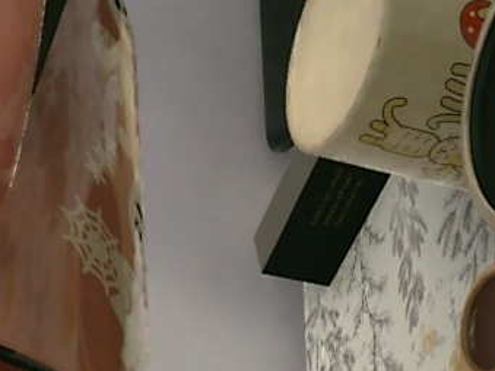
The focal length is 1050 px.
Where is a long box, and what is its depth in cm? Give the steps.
Pixel: (319, 225)
Endpoints: (271, 198), (356, 237)
Size in the image = sqrt((356 - 271)**2 + (237 - 198)**2) = 94 px
Physical size ~ 5.9 cm
Depth = focal length * physical size / size in the image = 1050 * 5.9 / 94 = 65.9 cm
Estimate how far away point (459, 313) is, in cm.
52.8
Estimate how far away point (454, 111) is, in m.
0.429
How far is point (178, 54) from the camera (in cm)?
81.3
